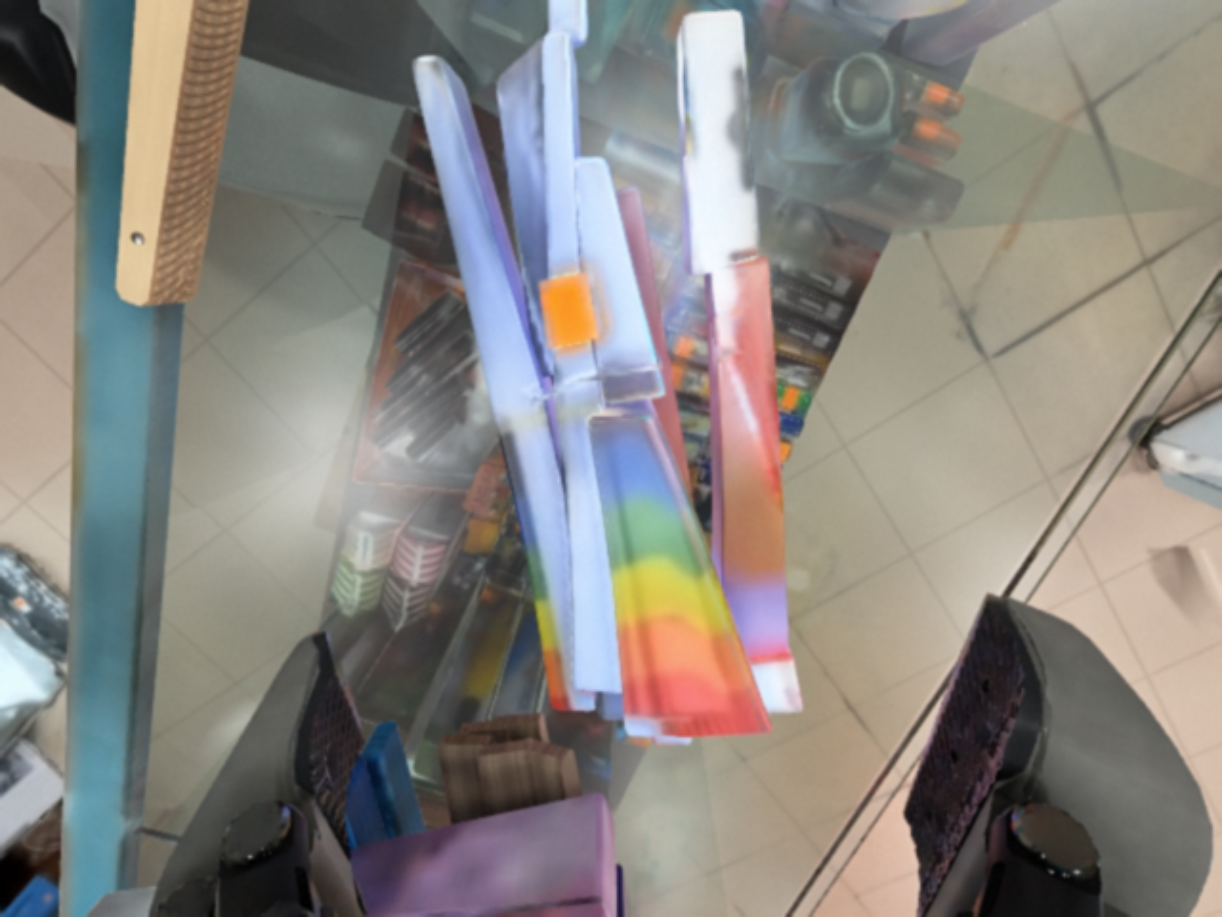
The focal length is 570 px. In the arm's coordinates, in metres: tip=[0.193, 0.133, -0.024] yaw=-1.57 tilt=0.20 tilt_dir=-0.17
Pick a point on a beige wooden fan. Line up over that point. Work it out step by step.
Beige wooden fan: pixel (201, 86)
Spot straight below the gripper: (634, 517)
Offset right in the image ≈ -0.126 m
Offset up in the image ≈ 0.126 m
Image right, in the arm's axes = (cos(yaw), sin(yaw)) = (cos(-1.57), sin(-1.57)) = (0.001, -1.000)
Image up, in the arm's axes = (-sin(yaw), cos(yaw)) = (1.000, 0.001)
Move = offset right × image right + offset up × image up = -0.126 × (0.001, -1.000) + 0.126 × (1.000, 0.001) = (0.126, 0.126) m
Target = tip + move = (0.193, 0.133) + (0.126, 0.126) = (0.319, 0.259) m
Length of the move = √(0.126² + 0.126²) = 0.178 m
Already lined up (within 0.02 m)? 0.178 ≥ 0.02, so no
